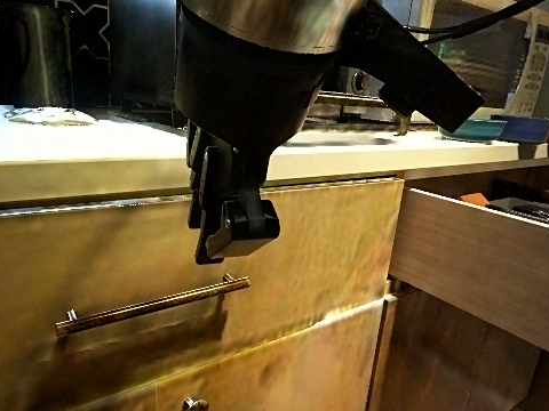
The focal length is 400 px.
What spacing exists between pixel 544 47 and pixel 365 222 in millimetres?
843

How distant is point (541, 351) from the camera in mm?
1286

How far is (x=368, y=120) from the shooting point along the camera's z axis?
0.93m

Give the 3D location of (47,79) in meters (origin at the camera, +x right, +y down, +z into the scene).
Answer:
(-0.418, -0.233, 0.717)

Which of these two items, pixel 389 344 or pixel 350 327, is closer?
pixel 350 327

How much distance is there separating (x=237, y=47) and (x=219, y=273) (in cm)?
31.9

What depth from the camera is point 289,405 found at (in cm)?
59.7

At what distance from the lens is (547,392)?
1286 mm

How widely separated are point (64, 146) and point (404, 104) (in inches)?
12.69

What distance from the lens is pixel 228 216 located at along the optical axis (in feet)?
0.69

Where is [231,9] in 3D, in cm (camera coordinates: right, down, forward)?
(-1.6, -7.4, 15.2)

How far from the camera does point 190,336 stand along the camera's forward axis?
44.9cm

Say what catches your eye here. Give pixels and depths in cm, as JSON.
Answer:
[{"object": "crumpled whitish sheet", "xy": [25, 117], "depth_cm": 53.7}, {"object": "metal container", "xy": [37, 58], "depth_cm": 70.1}]

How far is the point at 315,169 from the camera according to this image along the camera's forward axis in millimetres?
496

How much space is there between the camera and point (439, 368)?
87.0cm

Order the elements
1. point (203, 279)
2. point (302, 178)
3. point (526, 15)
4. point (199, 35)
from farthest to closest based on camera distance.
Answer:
point (526, 15) → point (302, 178) → point (203, 279) → point (199, 35)

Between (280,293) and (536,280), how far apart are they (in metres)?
0.32

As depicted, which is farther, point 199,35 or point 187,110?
point 187,110
